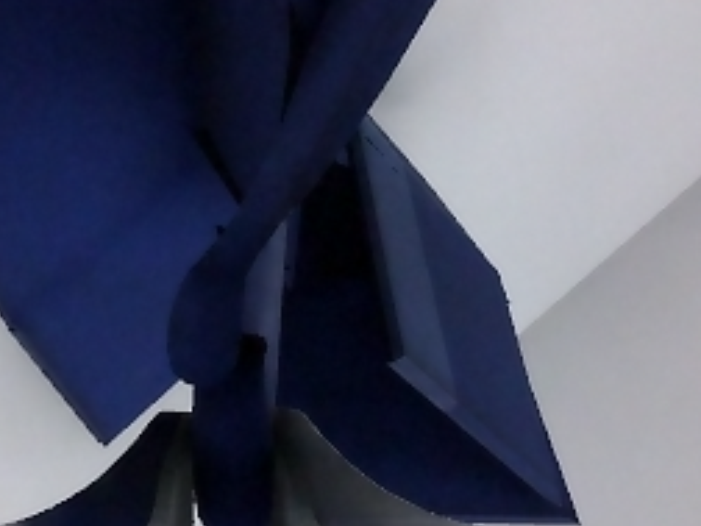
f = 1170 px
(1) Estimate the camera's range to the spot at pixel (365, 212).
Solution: Approximately 0.255 m
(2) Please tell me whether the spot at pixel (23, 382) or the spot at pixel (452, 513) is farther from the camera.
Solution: The spot at pixel (23, 382)
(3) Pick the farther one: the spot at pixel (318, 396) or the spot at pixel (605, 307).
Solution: The spot at pixel (605, 307)
